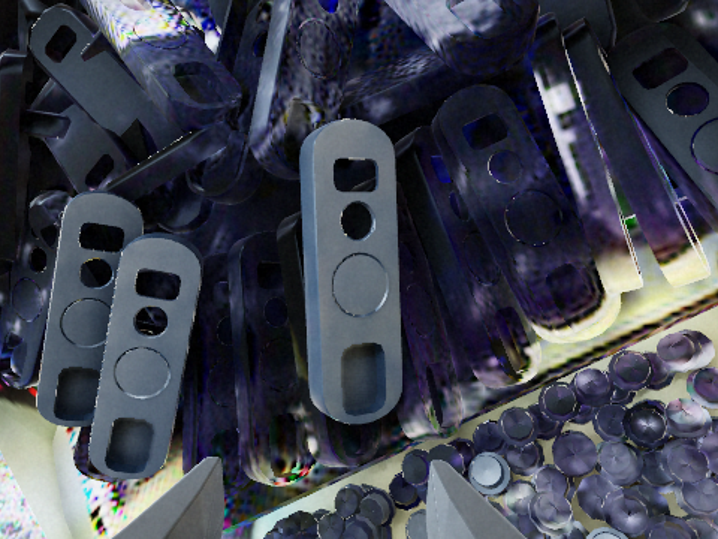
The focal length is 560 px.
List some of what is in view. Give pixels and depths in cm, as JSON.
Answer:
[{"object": "small dark disc", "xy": [555, 396], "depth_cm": 18.1}, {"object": "grey housing", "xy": [340, 387], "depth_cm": 16.6}, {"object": "small blue-grey cylinder", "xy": [491, 473], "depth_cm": 17.7}]

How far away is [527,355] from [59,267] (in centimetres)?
16.8

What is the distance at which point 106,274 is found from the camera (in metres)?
0.23

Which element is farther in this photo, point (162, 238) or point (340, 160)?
point (340, 160)

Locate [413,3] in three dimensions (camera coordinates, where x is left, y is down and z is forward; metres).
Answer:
(-0.015, -0.076, 0.161)

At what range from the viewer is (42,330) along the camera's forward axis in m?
0.24

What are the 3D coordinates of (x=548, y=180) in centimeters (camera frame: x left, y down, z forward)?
(-6.2, -2.9, 18.7)

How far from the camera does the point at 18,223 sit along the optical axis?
0.781 ft

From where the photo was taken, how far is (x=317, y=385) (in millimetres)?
165

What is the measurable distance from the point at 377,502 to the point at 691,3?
0.21 m

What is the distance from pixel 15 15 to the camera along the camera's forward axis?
23.3 centimetres

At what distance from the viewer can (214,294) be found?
0.22m

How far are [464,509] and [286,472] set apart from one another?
130 millimetres

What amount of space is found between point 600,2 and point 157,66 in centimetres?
15.1

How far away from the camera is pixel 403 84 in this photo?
0.19 m

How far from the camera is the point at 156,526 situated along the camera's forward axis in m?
0.08

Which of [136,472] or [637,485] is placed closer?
[637,485]

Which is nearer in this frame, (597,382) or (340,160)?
(597,382)
